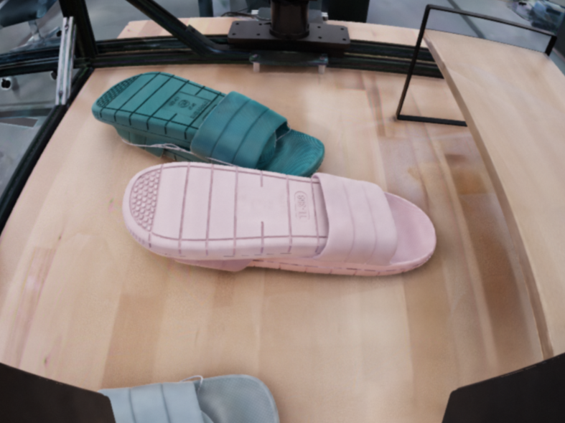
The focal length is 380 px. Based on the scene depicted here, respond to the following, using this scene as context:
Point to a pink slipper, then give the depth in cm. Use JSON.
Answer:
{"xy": [362, 247], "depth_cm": 33.7}

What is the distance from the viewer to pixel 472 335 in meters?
0.336

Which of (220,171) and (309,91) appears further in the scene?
(309,91)

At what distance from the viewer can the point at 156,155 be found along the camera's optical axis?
1.471 feet

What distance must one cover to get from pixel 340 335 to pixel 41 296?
1.008ft

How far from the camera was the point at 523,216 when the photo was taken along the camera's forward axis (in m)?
0.242

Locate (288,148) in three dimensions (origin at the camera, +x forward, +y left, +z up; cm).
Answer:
(45.8, -0.8, 7.6)

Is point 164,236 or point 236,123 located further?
point 236,123

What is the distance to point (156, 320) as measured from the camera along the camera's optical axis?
0.338m

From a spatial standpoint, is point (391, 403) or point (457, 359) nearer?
point (391, 403)

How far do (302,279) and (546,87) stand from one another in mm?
356

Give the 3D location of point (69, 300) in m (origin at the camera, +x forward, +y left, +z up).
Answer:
(0.341, 0.217, -0.094)

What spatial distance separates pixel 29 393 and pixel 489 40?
1.768 feet

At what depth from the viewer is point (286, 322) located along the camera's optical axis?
13.57 inches

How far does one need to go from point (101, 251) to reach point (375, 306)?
291 millimetres

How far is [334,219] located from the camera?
33.7 cm

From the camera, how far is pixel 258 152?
40.5 cm

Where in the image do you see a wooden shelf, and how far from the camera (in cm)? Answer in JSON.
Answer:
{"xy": [535, 124], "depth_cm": 30.9}

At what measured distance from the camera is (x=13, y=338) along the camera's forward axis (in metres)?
0.309
